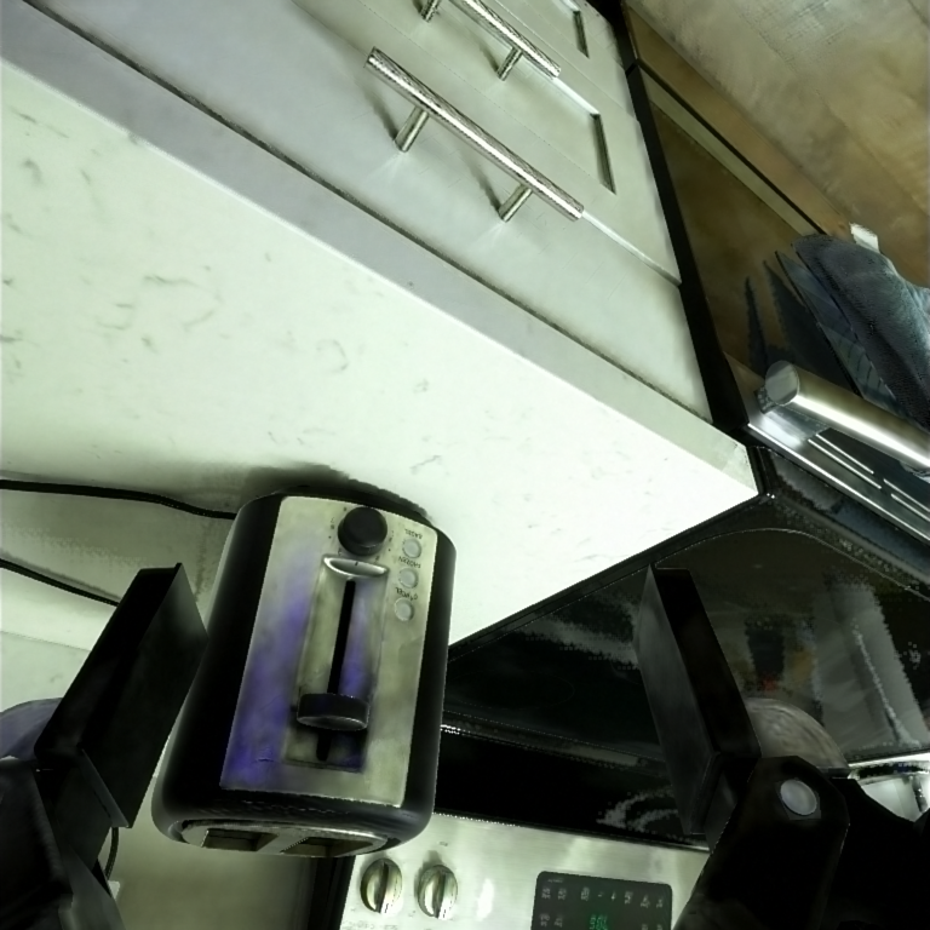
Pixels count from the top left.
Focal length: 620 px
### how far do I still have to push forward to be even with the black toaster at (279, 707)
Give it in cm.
9.1 cm

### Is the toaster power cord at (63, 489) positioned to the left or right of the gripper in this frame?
Left

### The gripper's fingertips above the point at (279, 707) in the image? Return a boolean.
True

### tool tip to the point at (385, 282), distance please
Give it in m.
0.179 m

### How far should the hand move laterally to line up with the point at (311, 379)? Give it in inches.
Left: 2.8 in

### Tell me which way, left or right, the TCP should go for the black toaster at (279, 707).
Left

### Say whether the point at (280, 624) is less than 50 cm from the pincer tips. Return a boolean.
True

